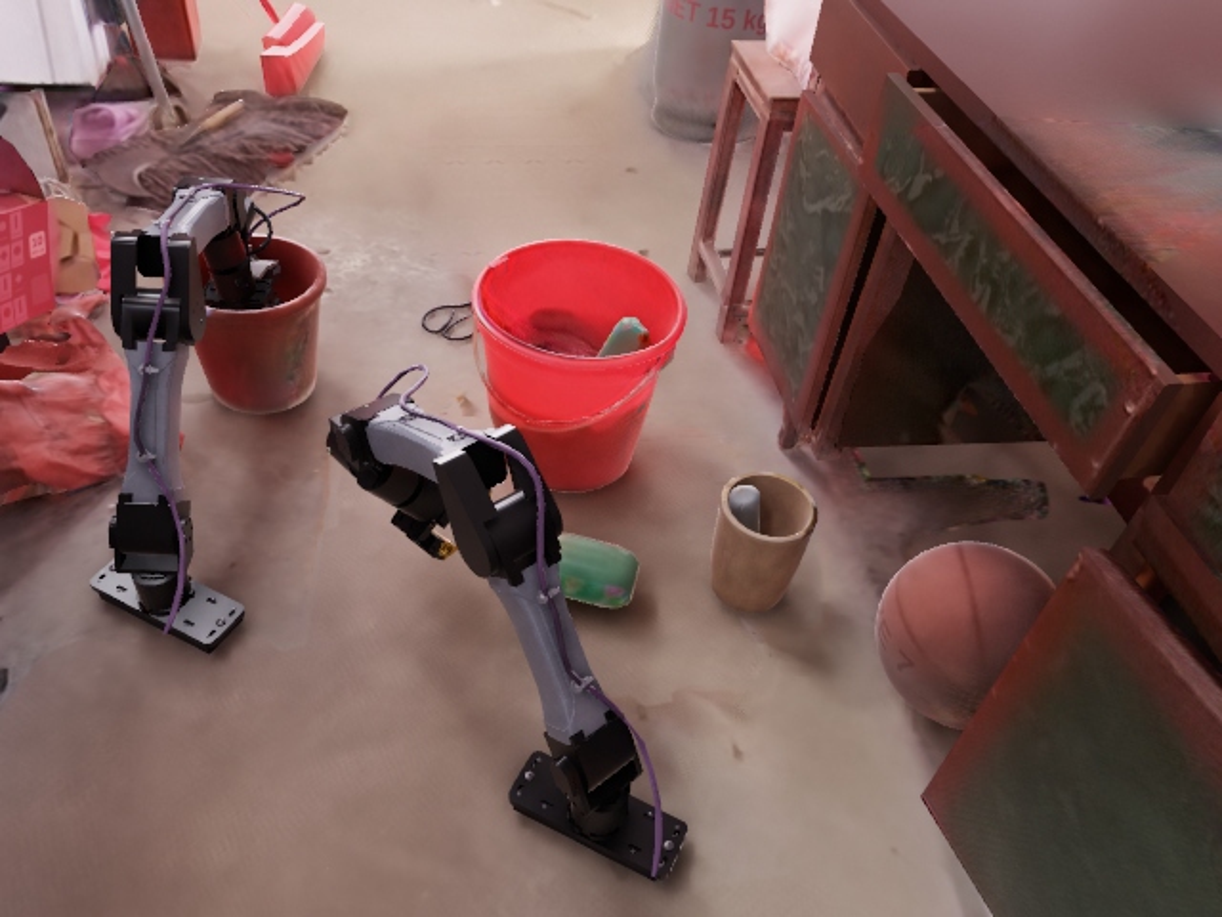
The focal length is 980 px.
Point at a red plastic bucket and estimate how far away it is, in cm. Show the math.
Position in the image: (581, 432)
Endpoints: (473, 321), (652, 396)
Size in pixels = sqrt((652 - 473)^2 + (396 - 321)^2) = 194 px
True size ≈ 27.5 cm
Depth = focal length * true size / size in pixels = 980 * 27.5 / 194 = 138.9 cm
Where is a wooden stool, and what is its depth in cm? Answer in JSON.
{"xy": [768, 86], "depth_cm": 151.0}
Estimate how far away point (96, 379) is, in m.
1.54
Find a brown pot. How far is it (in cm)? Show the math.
Position in the image: (745, 581)
Endpoints: (743, 611), (777, 474)
Size in pixels = sqrt((777 - 743)^2 + (611 - 474)^2) = 141 px
True size ≈ 19.5 cm
Depth = focal length * true size / size in pixels = 980 * 19.5 / 141 = 135.5 cm
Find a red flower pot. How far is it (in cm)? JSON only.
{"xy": [252, 373], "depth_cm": 149.4}
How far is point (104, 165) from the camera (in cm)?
198.8
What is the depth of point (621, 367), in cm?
129.2
